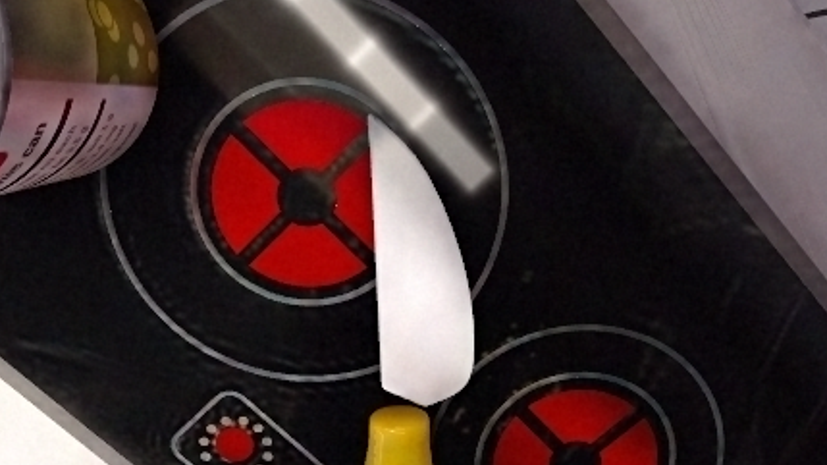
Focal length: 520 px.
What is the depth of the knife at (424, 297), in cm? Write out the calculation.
True span ≈ 6.8 cm
Edges: (417, 158), (430, 404)
Span in the image = √((430 − 417)² + (404 − 158)²) = 246 px
Depth = focal length × true span / span in the image = 520 × 6.8 / 246 = 14.4 cm
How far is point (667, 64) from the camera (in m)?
0.14
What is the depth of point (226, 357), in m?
0.15
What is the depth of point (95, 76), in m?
0.10
